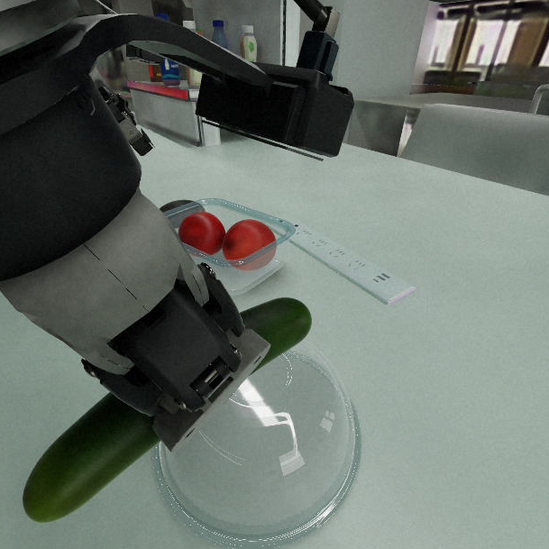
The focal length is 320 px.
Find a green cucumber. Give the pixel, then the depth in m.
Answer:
(97, 448), 0.129 m

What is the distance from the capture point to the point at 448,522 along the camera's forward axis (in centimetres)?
21.1

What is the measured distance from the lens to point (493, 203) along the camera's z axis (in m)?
0.692

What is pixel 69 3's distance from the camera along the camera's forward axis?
0.061m

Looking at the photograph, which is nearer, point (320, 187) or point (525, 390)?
point (525, 390)

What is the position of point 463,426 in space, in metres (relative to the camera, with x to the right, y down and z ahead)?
(0.161, 0.130, 0.267)

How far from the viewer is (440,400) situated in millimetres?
287

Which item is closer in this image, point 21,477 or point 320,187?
point 21,477

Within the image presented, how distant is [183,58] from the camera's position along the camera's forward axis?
0.121m

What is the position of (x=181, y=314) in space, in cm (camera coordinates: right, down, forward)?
(-2.7, 1.1, 9.3)

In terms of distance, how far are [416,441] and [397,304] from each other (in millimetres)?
180

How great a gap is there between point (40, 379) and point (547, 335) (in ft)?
1.770

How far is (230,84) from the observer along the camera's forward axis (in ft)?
0.445

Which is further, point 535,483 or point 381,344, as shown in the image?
point 381,344

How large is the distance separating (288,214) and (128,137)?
0.306 m

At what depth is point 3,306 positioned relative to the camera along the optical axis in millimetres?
397

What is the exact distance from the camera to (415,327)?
1.203ft

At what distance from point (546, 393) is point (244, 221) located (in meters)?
0.379
